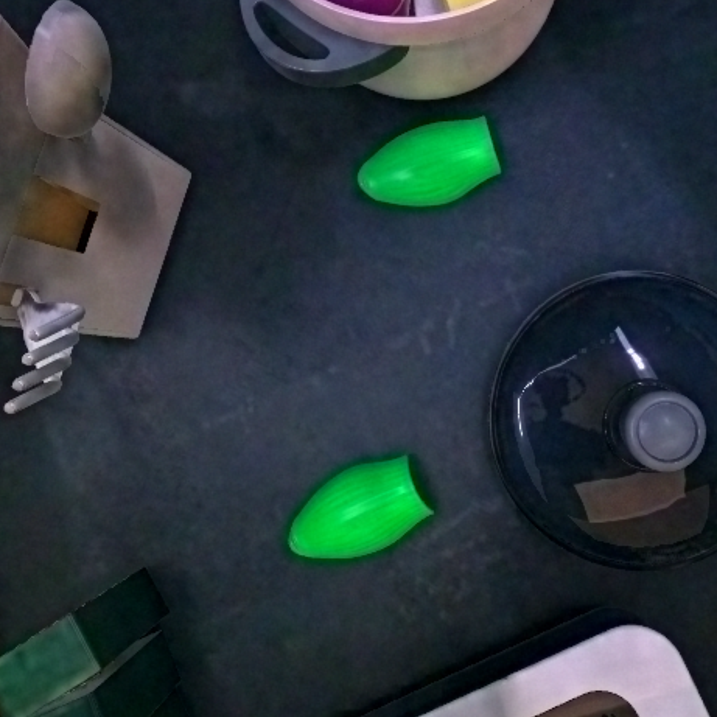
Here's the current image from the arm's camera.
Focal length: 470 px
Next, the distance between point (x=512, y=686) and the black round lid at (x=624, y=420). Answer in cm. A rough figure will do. 9 centimeters
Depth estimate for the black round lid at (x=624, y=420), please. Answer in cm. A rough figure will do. 15 centimeters
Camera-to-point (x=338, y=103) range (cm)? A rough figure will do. 20 centimeters
